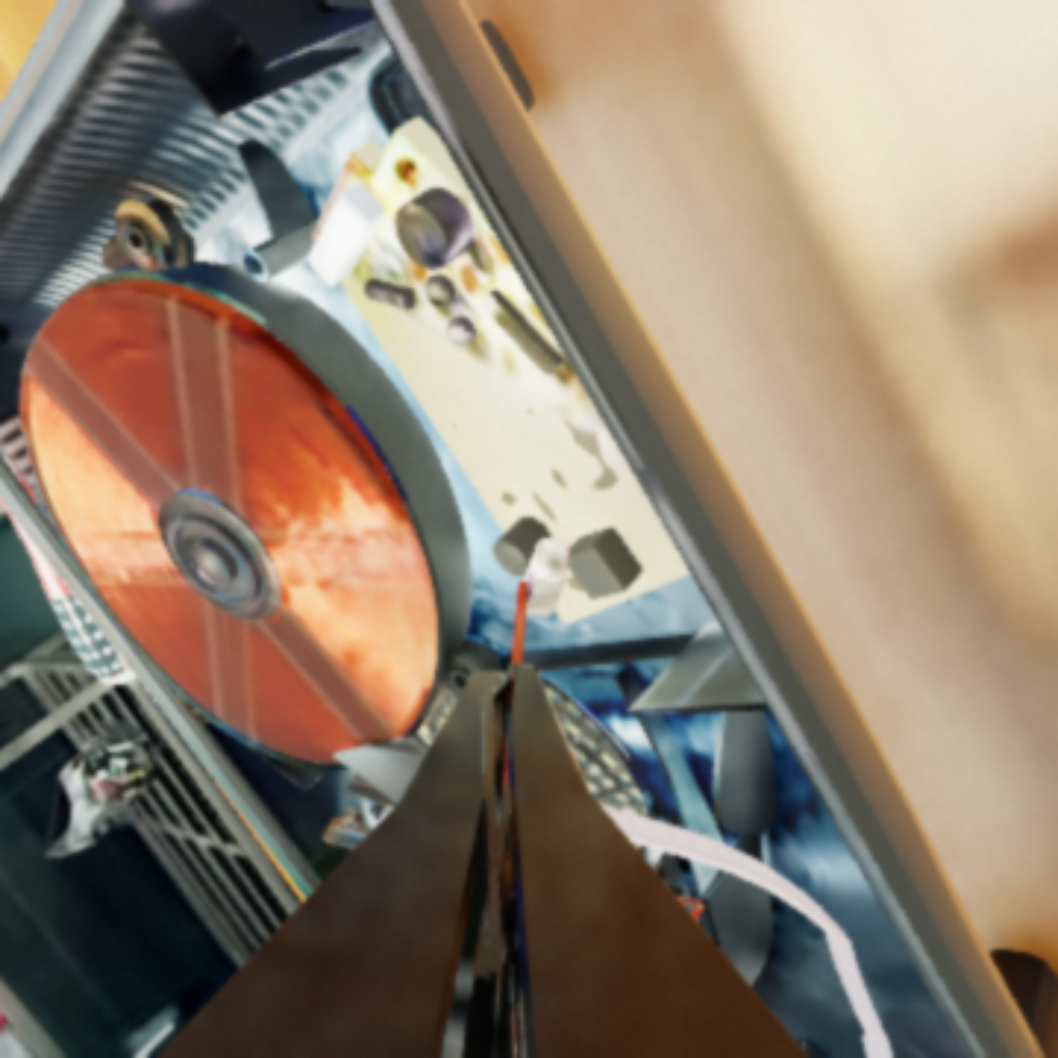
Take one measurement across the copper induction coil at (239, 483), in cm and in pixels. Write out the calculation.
Real size ≈ 13.6 cm
Opposite edges: (94, 279), (415, 731)
Size in pixels = sqrt((415 - 94)^2 + (731 - 279)^2) = 554 px
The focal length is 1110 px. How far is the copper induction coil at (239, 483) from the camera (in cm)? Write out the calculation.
Distance = focal length * real size / size in pixels = 1110 * 13.6 / 554 = 27.2 cm
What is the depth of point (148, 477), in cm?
29.3
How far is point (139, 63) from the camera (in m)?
0.21
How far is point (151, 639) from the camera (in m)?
0.34
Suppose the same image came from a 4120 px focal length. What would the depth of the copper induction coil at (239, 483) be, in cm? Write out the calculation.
Distance = focal length * real size / size in pixels = 4120 * 13.6 / 554 = 101.1 cm
